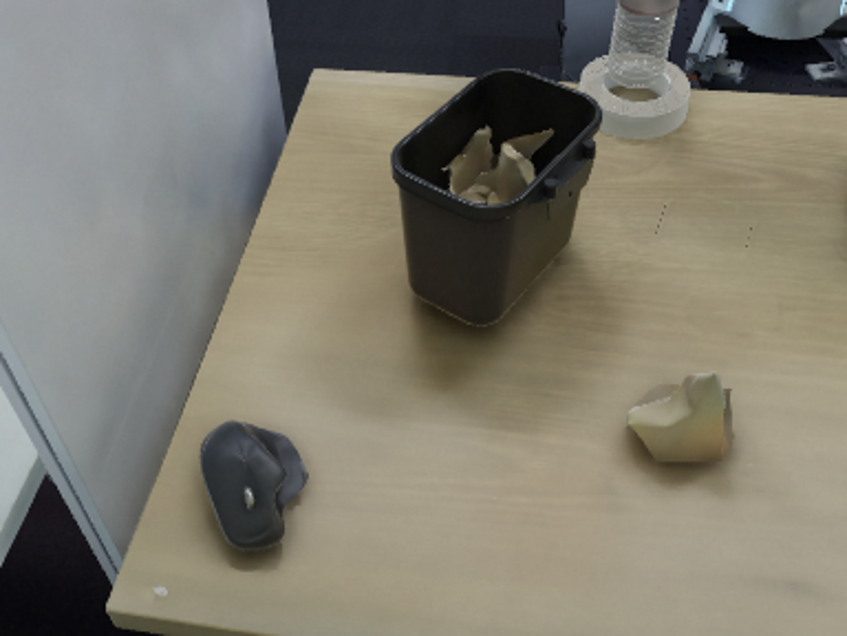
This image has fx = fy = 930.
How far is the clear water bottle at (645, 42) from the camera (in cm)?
101.2
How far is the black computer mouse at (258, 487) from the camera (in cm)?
78.4
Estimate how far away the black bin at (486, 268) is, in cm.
87.2
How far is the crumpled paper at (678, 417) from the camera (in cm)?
77.9
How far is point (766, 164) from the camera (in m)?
1.019
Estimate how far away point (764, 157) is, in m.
1.027
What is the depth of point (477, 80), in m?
0.864
